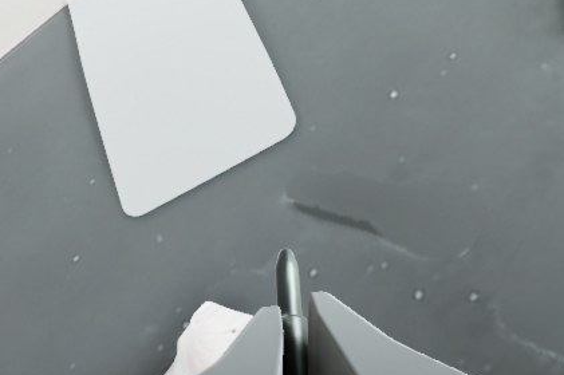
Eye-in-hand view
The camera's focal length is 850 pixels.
From the hand's current position, the light grey rectangular sheet at (193, 66) is to the left.
Seen from the camera, the light grey rectangular sheet at (193, 66) lies at a depth of 0.34 metres.
